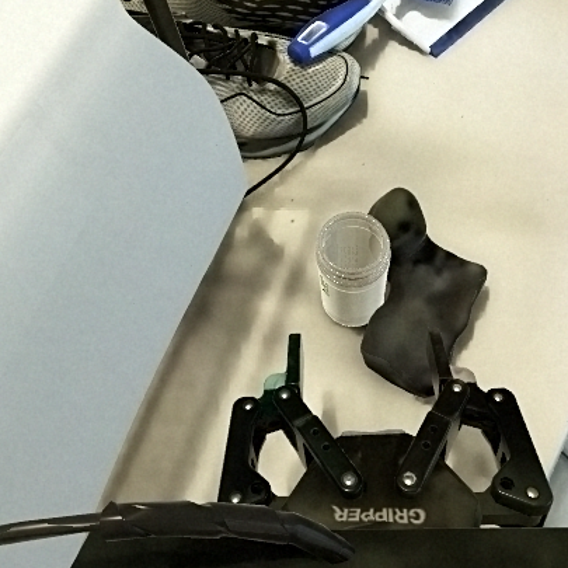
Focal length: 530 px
- Which is nearer to us in this shot, the spot at (359,397) or the clear bottle seen at (349,278)? Use a full sentence.
- Measured from the camera, the closer of the spot at (359,397) and the clear bottle seen at (349,278) is the clear bottle seen at (349,278).
- I'd like to know the distance between the clear bottle seen at (349,278) and the spot at (226,456). Use a full sentence.
- The distance separating the clear bottle seen at (349,278) and the spot at (226,456) is roughly 12.8 centimetres.
- Length of the straight line joining the spot at (459,276) and the spot at (376,556)? Use a full sentence.
- As the crow flies, the spot at (459,276) to the spot at (376,556) is 27.6 centimetres.
- depth of the spot at (453,314)
Use a full sentence.
- The spot at (453,314) has a depth from the camera of 37.4 centimetres.
- Tell me: the spot at (376,556) or the spot at (459,276), which is nearer the camera? Use a full sentence.
- Looking at the spot at (376,556) and the spot at (459,276), what sits nearer the lens is the spot at (376,556).
- I'd like the distance from the camera to the spot at (376,397). Tell me briefly.
- The spot at (376,397) sits 38.8 centimetres from the camera.
- Depth estimate for the spot at (425,306), please. Use a full sentence.
- Seen from the camera, the spot at (425,306) lies at a depth of 37.9 centimetres.
